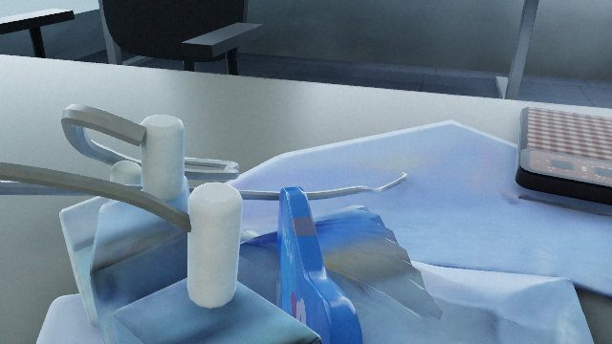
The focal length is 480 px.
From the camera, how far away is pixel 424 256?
0.26 m

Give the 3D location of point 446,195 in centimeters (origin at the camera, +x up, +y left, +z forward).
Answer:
(-1.6, -9.5, 32.7)

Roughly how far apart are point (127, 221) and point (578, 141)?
374 millimetres

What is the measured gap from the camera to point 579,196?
1.054ft

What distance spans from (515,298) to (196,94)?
416 millimetres

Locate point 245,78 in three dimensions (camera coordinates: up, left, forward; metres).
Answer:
(0.114, 0.074, 0.587)

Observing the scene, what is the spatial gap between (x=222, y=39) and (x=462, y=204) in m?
0.81

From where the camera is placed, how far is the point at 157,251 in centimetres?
11.4

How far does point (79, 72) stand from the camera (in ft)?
1.99

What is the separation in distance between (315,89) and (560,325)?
1.308ft

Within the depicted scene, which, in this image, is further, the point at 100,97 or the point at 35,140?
the point at 100,97

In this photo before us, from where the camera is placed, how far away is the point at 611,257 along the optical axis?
266 millimetres

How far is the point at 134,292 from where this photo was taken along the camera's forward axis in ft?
0.38

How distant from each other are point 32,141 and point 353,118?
286mm

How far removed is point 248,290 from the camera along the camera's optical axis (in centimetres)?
10.7

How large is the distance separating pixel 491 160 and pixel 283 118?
19.4 cm

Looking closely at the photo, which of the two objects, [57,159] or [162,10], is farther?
[162,10]

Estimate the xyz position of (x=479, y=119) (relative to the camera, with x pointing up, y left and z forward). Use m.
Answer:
(0.051, -0.169, 0.469)

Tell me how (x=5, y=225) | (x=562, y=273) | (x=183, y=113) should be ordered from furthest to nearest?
(x=183, y=113), (x=5, y=225), (x=562, y=273)

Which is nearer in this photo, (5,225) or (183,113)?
(5,225)

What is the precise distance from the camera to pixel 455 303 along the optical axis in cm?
18.8

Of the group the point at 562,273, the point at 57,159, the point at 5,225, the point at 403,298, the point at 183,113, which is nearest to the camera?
the point at 403,298

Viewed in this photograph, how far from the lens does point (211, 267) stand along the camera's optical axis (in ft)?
0.31
